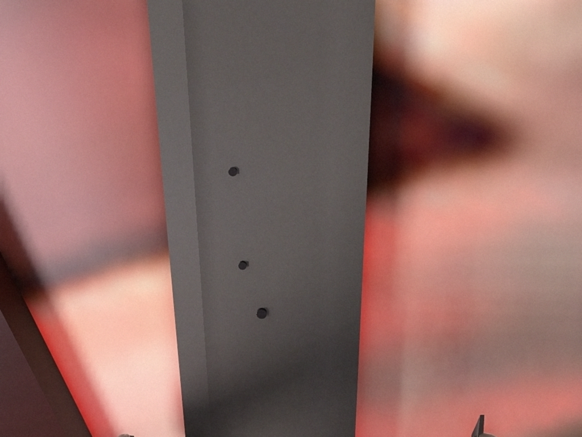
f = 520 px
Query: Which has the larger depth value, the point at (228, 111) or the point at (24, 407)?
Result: the point at (24, 407)
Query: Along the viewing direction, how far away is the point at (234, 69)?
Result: 0.077 meters
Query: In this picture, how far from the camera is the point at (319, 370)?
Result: 0.093 meters
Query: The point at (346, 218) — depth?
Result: 0.083 meters
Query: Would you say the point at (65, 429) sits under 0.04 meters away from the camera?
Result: nope
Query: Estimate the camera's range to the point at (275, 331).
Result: 0.091 meters
